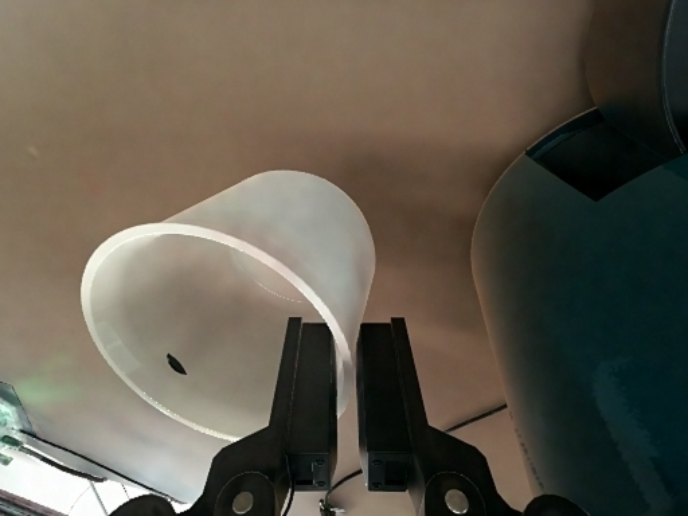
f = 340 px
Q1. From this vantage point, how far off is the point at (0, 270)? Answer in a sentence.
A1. The point at (0, 270) sits 53.1 cm from the camera.

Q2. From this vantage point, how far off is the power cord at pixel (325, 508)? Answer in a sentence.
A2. The power cord at pixel (325, 508) sits 59.7 cm from the camera.

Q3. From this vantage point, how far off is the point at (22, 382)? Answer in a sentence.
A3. The point at (22, 382) sits 68.5 cm from the camera.

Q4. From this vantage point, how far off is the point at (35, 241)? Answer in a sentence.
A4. The point at (35, 241) sits 47.9 cm from the camera.

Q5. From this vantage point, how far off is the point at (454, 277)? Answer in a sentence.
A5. The point at (454, 277) sits 34.9 cm from the camera.

